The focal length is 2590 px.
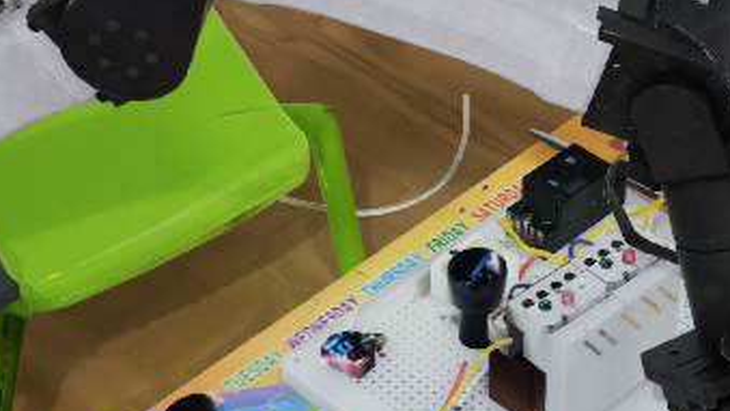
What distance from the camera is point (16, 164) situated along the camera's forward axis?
1.686 meters

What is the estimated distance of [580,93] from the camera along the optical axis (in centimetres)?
117.4

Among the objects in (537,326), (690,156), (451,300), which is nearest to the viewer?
(690,156)

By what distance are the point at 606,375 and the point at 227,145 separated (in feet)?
1.393

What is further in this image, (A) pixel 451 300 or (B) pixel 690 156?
(A) pixel 451 300

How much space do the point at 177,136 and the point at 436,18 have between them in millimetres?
554

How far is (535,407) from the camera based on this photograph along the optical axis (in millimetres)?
1376

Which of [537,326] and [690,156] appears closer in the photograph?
[690,156]

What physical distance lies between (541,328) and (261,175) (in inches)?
15.58

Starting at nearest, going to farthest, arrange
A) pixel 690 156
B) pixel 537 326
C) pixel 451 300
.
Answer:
pixel 690 156, pixel 537 326, pixel 451 300

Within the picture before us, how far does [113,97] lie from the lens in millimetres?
1232

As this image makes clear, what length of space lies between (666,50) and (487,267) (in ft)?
0.962

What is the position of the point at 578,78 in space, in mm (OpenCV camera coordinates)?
(96, -57, 1168)

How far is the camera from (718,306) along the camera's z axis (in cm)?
123.1

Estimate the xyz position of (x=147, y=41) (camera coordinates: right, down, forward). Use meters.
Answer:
(-0.099, -0.075, 1.191)

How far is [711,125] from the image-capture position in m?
1.163

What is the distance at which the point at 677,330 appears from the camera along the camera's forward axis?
4.542 ft

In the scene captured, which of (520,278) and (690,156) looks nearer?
(690,156)

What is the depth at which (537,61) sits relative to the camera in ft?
3.841

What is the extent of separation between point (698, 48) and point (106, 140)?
2.077ft

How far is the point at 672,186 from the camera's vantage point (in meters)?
1.219

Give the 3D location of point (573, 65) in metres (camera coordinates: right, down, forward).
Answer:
(0.094, -0.063, 1.163)

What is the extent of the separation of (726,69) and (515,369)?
26.6 centimetres
